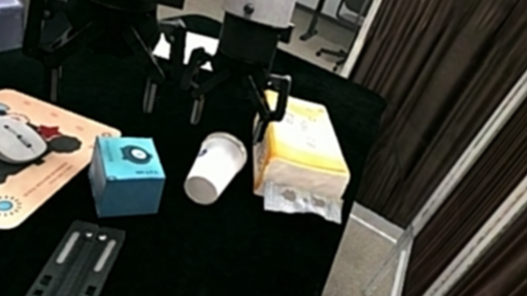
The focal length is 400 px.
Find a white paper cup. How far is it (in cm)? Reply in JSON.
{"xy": [198, 186], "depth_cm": 55.9}
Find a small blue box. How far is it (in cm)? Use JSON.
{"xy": [114, 175], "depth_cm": 47.2}
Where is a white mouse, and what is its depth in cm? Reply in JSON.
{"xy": [9, 141], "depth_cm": 52.0}
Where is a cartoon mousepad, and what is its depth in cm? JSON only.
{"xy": [70, 137], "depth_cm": 60.3}
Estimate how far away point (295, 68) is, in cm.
122.6
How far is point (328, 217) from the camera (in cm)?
56.9
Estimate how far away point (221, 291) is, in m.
0.46
